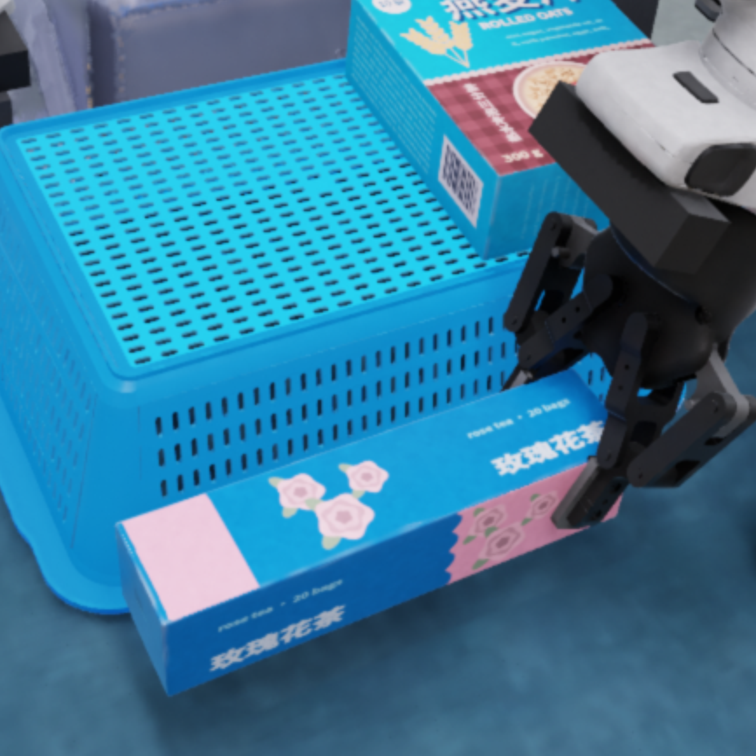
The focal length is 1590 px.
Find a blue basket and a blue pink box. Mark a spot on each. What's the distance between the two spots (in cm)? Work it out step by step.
Blue basket: pixel (44, 444), depth ≈ 73.8 cm
Blue pink box: pixel (213, 577), depth ≈ 60.5 cm
Difference across the image ≈ 11.2 cm
Depth difference = 73.8 - 60.5 = 13.3 cm
Straight-line distance = √(difference across the image² + depth difference²) = √(11.2² + 13.3²) = 17.4 cm
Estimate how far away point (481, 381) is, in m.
0.783
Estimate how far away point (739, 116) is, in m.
0.605
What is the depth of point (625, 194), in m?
0.603
